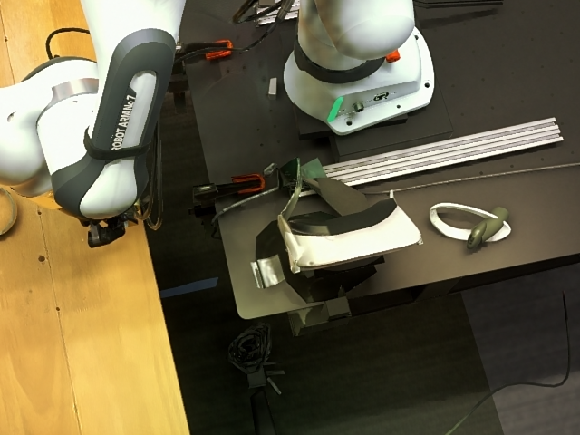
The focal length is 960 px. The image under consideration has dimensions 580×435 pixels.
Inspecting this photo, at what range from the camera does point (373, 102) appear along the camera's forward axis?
141.3cm

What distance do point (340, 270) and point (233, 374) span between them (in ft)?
3.169

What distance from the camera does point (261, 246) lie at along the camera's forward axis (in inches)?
56.07

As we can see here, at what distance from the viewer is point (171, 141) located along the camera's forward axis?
2367mm

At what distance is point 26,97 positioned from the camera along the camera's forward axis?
100.7 centimetres

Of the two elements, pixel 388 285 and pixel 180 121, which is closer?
pixel 388 285

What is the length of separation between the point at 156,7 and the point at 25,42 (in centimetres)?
69.4

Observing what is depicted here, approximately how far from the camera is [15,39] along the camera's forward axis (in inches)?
58.54

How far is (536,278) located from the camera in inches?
91.03

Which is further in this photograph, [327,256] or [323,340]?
[323,340]

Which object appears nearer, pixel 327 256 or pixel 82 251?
pixel 327 256

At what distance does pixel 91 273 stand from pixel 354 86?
46.1cm

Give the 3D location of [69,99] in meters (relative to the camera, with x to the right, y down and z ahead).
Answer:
(-0.231, -0.124, 1.007)

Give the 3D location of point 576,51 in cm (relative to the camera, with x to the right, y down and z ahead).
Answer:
(46.2, -26.8, 155.0)

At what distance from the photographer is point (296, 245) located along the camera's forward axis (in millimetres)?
1266

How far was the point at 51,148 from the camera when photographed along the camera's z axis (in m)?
1.001

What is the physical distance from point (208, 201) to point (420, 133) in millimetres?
335
